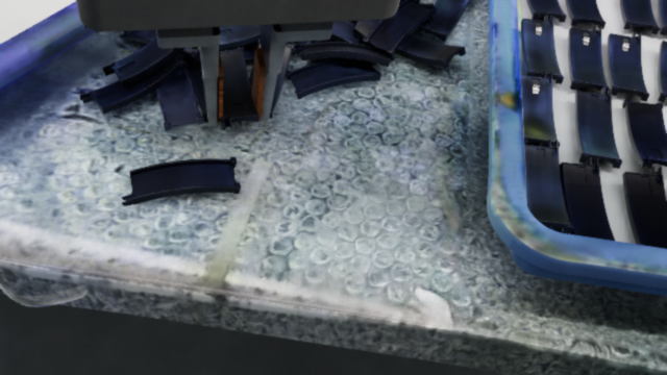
the blue parts tray at (571, 265) or the spot at (29, 317) nearer to camera
Return JSON.
Answer:
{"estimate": "blue parts tray at (571, 265)"}
I'd like the distance from the camera to the spot at (136, 73). (Unit: centimetres) Return JSON.
Answer:
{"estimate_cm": 38.3}
Let me know the depth of the spot at (205, 195). (Unit: centimetres) Return JSON.
Answer:
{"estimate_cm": 35.1}
Give the depth of the spot at (132, 258) relative to the camera. (Unit: centimetres) Return JSON.
Answer:
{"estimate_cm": 32.4}
